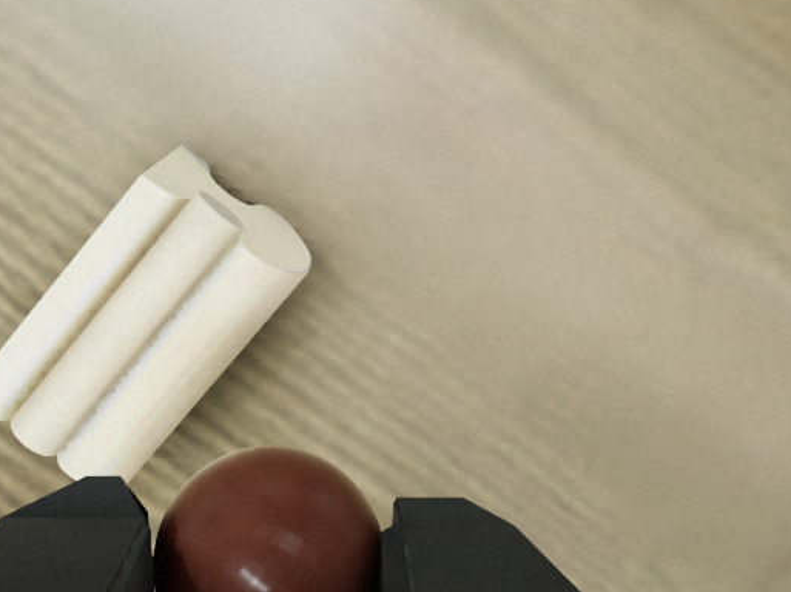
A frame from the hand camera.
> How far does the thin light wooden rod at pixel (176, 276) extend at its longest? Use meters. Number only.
0.049
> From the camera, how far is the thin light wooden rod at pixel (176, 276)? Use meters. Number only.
0.154
